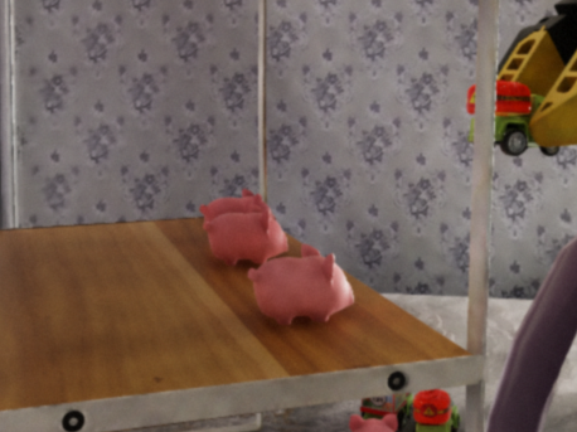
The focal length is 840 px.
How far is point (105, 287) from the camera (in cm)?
43.5
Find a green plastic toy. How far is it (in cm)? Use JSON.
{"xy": [431, 418], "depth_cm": 59.1}
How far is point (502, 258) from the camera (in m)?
1.04
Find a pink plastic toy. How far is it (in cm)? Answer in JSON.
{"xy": [275, 289], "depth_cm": 37.5}
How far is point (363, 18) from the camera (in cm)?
103.4
